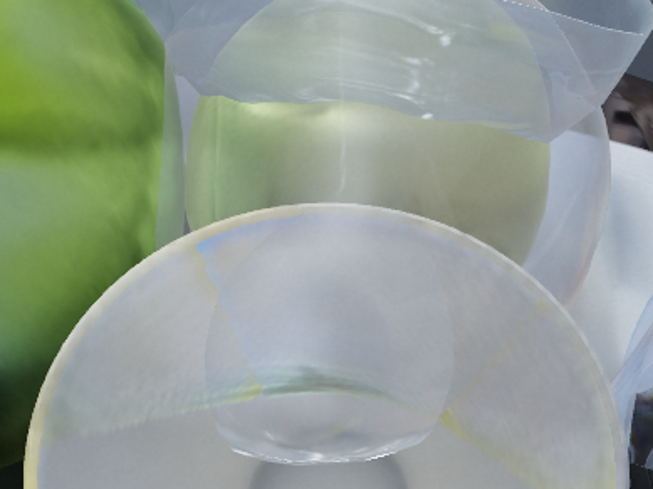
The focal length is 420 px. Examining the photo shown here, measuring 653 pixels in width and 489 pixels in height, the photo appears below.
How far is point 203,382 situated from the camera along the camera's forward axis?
9.1cm

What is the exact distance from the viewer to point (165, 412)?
0.081 meters

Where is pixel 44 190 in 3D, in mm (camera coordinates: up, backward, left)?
(9, -59, 48)

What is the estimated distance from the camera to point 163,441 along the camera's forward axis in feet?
0.266

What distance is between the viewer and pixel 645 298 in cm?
17.7

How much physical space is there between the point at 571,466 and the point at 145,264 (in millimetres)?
79

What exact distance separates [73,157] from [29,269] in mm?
21

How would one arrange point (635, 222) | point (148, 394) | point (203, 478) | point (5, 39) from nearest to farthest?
point (5, 39) < point (148, 394) < point (203, 478) < point (635, 222)

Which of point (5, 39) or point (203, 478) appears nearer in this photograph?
point (5, 39)

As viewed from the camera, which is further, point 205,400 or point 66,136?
point 205,400

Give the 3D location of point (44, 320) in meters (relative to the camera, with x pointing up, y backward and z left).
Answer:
(-0.014, -0.061, 0.049)

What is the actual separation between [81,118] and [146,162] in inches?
0.75

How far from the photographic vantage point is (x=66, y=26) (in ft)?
0.209

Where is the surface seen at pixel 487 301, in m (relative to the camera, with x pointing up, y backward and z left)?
(-0.010, -0.071, -0.029)

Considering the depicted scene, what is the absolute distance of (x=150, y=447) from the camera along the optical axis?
7.6 centimetres

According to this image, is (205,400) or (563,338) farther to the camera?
(205,400)

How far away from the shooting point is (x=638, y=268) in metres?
0.189

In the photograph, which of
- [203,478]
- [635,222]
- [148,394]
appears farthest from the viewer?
[635,222]

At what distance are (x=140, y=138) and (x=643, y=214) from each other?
0.277 m

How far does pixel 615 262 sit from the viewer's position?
7.54 inches

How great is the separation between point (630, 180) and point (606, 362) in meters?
0.147

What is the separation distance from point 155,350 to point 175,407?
0.019m

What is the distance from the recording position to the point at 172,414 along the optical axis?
84mm
